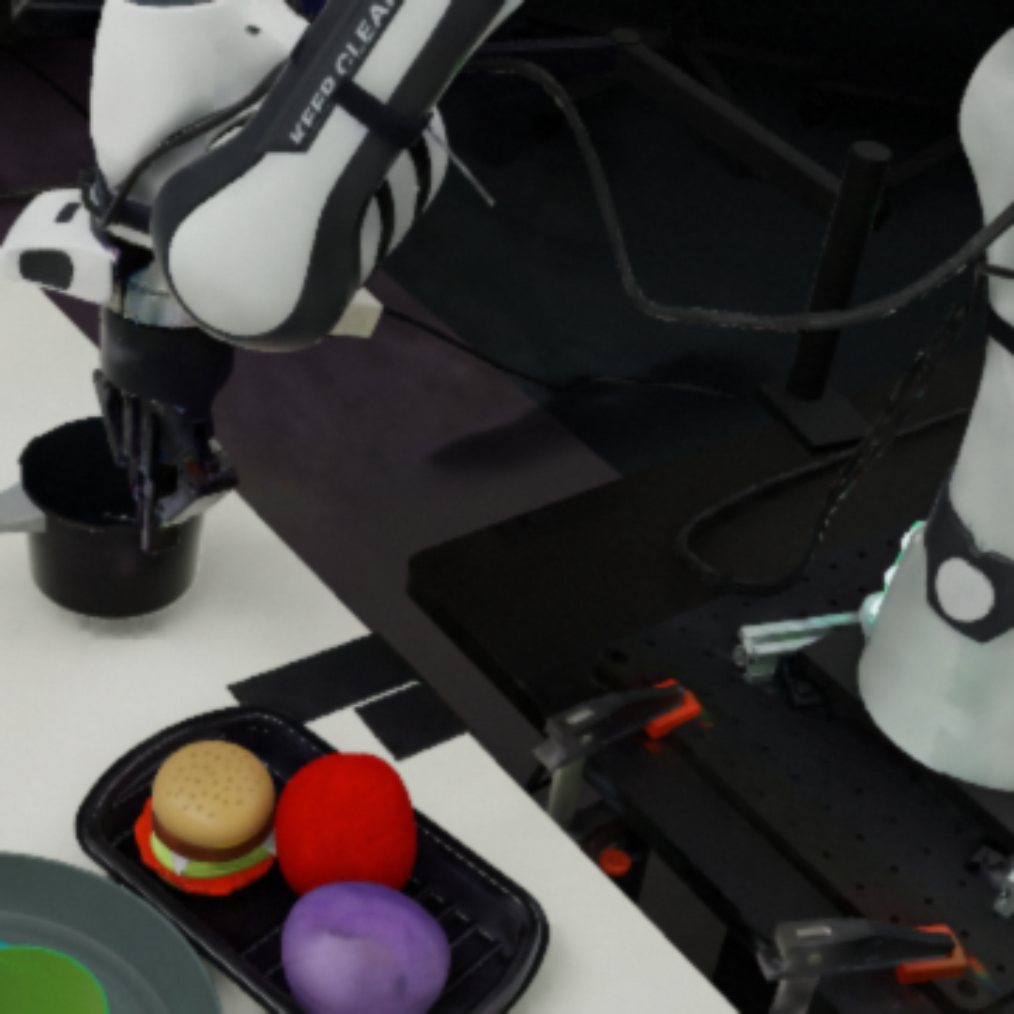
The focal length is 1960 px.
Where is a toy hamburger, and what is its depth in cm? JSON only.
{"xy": [223, 821], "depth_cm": 101.4}
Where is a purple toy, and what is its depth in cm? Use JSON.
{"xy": [364, 928], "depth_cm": 95.5}
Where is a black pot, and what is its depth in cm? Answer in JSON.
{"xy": [71, 474], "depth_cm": 124.3}
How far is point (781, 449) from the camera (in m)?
1.378
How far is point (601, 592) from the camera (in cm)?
124.5
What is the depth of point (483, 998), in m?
0.980
